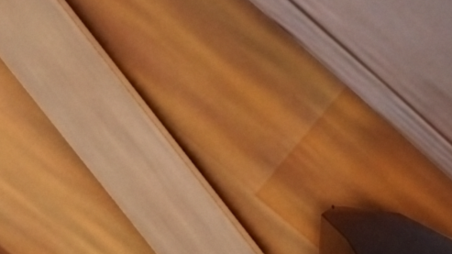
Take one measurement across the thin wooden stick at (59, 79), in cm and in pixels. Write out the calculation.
Real span ≈ 1.1 cm
Opposite edges: (34, 100), (101, 47)
Span in the image = √((101 − 34)² + (100 − 47)²) = 85 px
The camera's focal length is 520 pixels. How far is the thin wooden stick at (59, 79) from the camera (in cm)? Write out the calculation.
Depth = focal length × real span / span in the image = 520 × 1.1 / 85 = 6.7 cm
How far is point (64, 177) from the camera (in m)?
0.075
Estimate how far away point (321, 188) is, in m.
0.075
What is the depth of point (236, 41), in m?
0.074
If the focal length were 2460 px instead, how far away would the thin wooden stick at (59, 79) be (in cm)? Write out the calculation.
Depth = focal length × real span / span in the image = 2460 × 1.1 / 85 = 31.8 cm
